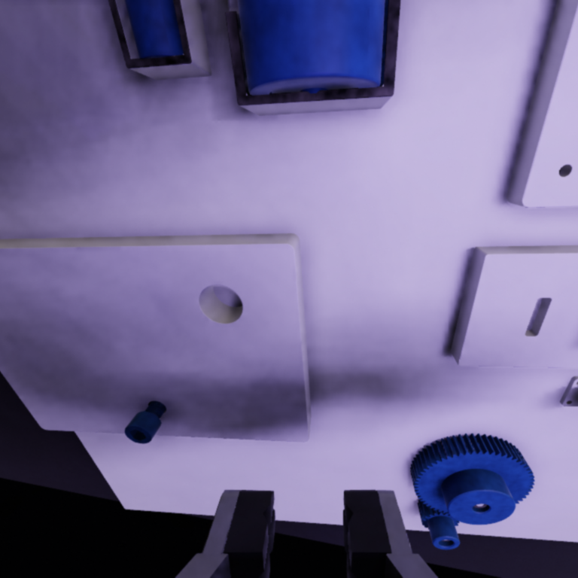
(1) tcp to the small blue stepped cylinder at pixel [150, 419] along the approach axis, how far
Solution: Approx. 4.0cm
(2) Across and up/down, how far is the small blue gear at pixel [440, 522] from where the TCP is pointing?
Solution: 7.7cm right, then 9.0cm down
(3) What is the fingertip distance to the large blue gear at pixel [444, 482]?
Solution: Approx. 10.4cm
(4) how much to nudge the hand left or right for the small blue stepped cylinder at pixel [150, 419]
Solution: 7.3cm left
(5) Compute the x-y correction (gripper frame, no approach) needed to point the gripper at the spot at [174, 5].
Solution: 3.3cm left, then 13.7cm up
